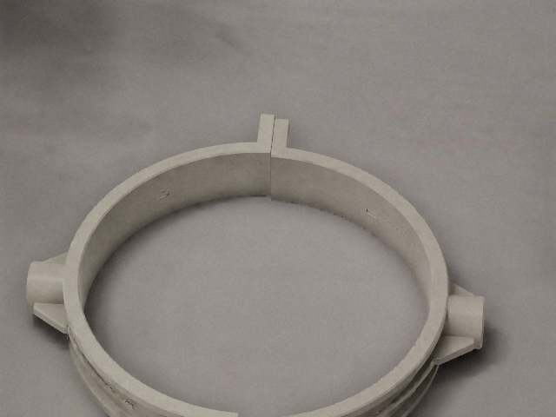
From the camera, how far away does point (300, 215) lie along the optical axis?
0.72m

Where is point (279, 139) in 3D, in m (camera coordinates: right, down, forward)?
(0.000, -0.023, 0.713)

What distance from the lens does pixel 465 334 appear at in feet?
2.18

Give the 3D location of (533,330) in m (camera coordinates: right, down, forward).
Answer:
(0.080, 0.038, 0.682)

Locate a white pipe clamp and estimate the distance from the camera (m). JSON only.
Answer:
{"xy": [230, 171], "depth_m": 0.714}

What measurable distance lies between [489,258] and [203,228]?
9.3 cm

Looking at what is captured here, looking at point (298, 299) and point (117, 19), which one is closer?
point (298, 299)

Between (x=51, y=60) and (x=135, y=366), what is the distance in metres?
0.15

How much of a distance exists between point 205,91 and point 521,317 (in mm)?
147

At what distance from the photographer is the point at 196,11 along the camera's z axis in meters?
0.79

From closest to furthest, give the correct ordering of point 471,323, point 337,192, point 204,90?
point 471,323 → point 337,192 → point 204,90

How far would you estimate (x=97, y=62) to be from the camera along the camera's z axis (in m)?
0.77

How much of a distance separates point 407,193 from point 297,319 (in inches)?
2.67

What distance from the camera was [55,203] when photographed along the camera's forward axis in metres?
0.72

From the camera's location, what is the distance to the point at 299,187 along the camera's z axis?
715mm

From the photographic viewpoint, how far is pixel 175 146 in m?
0.74

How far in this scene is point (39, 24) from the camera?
78.5cm

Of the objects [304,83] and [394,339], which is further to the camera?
[304,83]
